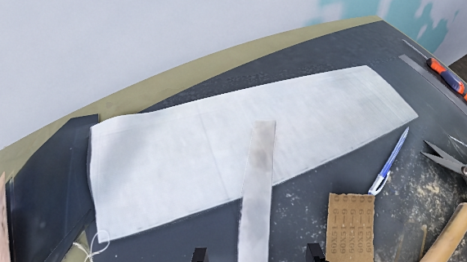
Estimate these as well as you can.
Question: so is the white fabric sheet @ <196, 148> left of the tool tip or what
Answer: Yes

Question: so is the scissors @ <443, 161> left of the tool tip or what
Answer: No

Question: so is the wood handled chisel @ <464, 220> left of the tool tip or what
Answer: No

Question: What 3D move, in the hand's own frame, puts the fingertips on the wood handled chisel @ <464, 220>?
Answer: 0.269 m right; 0.045 m down; 0.041 m forward

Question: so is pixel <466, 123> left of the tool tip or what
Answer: No

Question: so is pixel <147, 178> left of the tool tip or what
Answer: Yes

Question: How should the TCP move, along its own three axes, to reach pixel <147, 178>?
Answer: 0.142 m left; 0.011 m down; 0.150 m forward

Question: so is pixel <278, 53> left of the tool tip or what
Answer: No

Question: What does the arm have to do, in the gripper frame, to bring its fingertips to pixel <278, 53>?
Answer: 0.054 m right; 0.162 m up; 0.334 m forward

